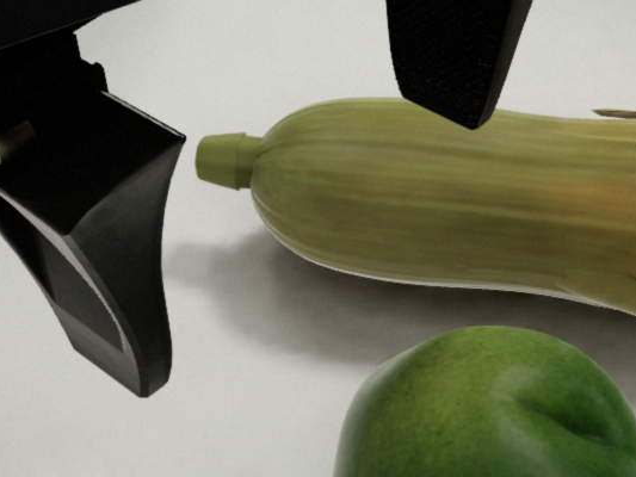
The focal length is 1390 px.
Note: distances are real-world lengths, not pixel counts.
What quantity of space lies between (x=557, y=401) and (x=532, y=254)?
0.266 ft

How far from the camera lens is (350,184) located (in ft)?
1.149

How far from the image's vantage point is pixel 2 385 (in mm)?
360

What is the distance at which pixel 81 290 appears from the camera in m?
0.233

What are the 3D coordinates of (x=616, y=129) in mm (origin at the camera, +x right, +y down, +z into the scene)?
(76, -28, 350)

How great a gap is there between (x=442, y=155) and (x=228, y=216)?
8.0 cm

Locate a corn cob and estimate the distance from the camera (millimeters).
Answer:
(451, 183), 346 millimeters

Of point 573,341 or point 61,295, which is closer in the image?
point 61,295

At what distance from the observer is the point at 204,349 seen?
0.366m

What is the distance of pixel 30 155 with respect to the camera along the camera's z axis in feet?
0.616

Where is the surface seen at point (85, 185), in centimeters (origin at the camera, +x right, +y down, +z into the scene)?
(-3.1, -0.7, 18.3)

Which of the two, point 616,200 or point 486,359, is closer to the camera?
point 486,359

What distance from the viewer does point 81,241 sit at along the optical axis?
0.192 meters

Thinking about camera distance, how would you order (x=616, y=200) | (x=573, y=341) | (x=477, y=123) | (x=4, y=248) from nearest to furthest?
(x=477, y=123), (x=616, y=200), (x=573, y=341), (x=4, y=248)

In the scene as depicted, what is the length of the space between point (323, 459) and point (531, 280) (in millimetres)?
70

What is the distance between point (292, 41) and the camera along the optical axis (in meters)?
0.460

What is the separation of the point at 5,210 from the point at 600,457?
0.121 m

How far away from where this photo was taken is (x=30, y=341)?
14.56 inches
